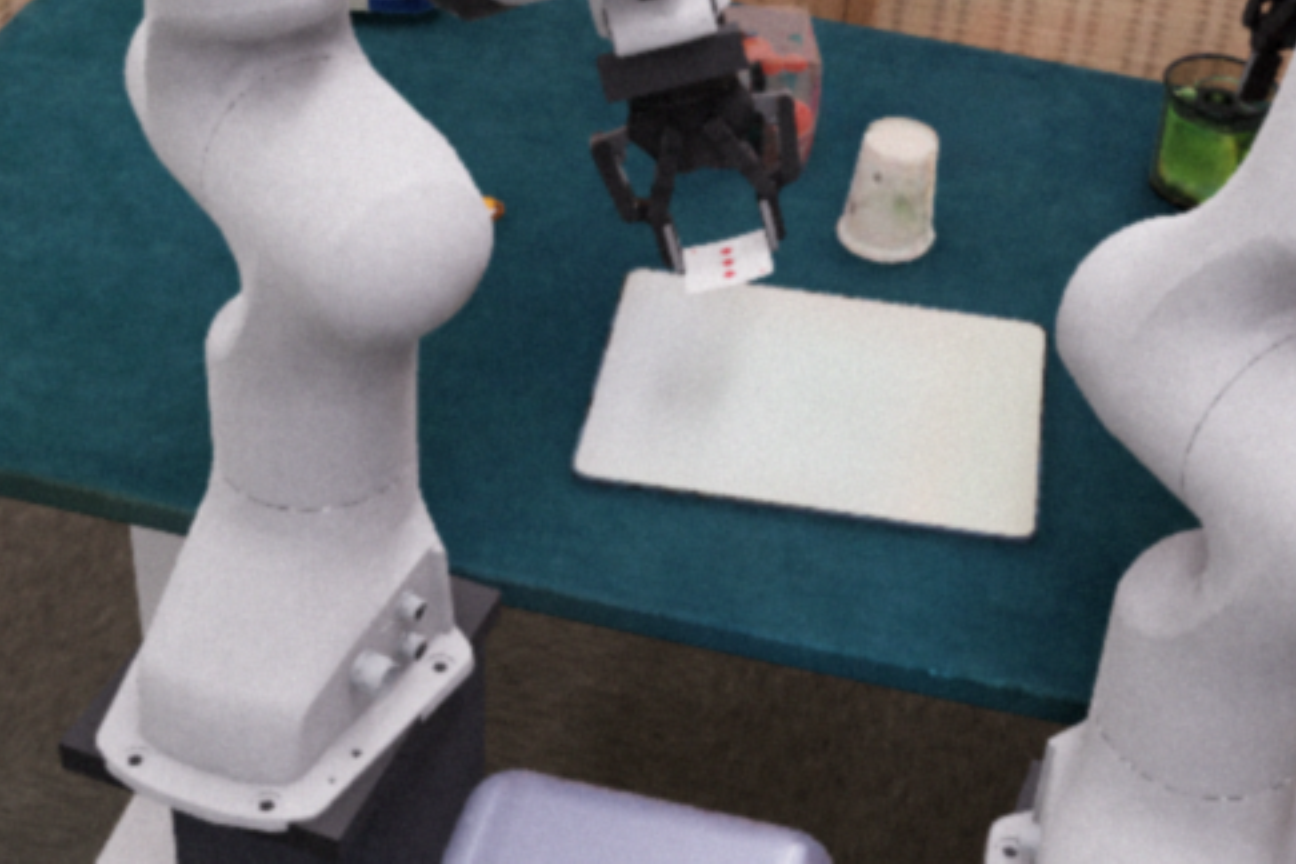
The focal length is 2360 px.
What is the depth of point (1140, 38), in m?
2.33
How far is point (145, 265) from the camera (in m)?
1.67
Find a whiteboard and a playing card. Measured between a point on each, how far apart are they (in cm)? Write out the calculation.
Whiteboard: at (964, 382), depth: about 162.8 cm
Playing card: at (734, 254), depth: about 156.4 cm
Offset across the image: about 17.9 cm
Depth offset = 162.8 - 156.4 = 6.4 cm
Distance = sqrt(offset across the image^2 + depth offset^2) = sqrt(17.9^2 + 6.4^2) = 19.0 cm
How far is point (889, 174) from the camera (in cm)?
170.8
